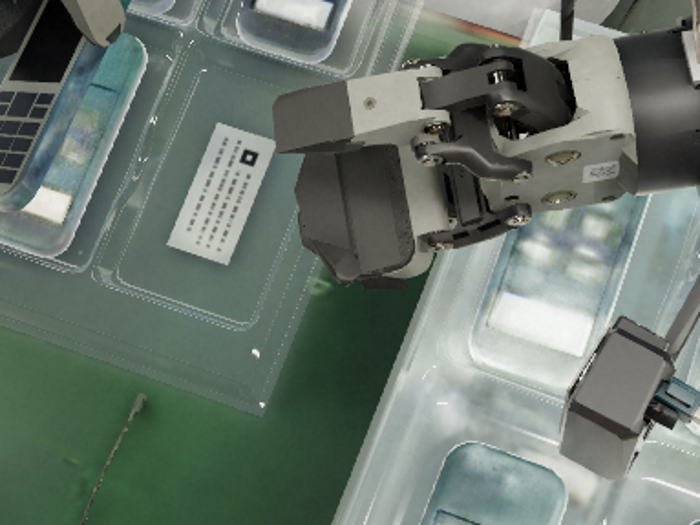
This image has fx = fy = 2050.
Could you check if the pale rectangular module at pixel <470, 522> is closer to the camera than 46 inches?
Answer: Yes
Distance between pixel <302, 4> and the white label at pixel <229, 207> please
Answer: 4.5 inches
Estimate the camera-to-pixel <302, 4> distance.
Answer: 42.1 inches
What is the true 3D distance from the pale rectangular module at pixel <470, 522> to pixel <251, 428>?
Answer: 7.8 inches
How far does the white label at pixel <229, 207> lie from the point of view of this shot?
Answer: 41.2 inches
